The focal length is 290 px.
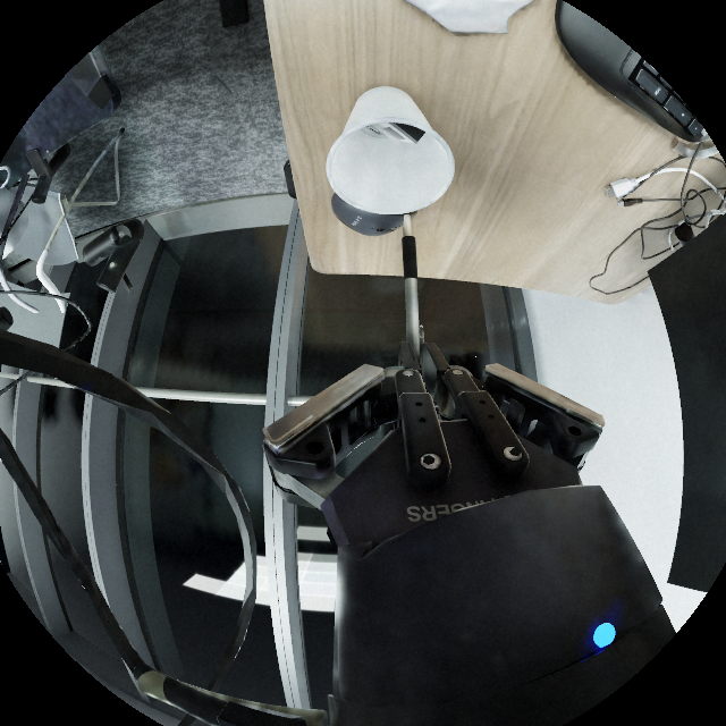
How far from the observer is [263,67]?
506 millimetres

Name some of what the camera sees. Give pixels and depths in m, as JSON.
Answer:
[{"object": "white paper cup", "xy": [394, 183], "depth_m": 0.209}, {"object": "black cables", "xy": [625, 203], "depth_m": 0.224}, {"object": "silver pen", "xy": [408, 277], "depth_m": 0.171}]

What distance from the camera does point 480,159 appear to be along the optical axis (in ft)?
0.781

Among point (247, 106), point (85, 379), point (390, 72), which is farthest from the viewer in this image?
point (247, 106)

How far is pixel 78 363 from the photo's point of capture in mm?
31

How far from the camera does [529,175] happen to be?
244 millimetres

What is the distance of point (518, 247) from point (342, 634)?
1.603 feet

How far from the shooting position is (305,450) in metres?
0.082

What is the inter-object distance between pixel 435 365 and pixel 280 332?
33.74 inches

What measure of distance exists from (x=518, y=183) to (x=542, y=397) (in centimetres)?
30.3

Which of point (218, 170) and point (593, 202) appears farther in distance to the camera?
point (218, 170)

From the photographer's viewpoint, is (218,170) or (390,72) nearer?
(390,72)

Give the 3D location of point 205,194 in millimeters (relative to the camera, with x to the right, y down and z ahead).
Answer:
(-735, -788, 1033)

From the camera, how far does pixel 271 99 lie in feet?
2.083

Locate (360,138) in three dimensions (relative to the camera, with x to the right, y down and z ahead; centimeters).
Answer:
(-0.3, -20.7, 20.8)

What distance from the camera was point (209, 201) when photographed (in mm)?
1088

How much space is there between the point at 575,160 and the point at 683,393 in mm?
304

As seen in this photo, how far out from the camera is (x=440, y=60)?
0.439ft
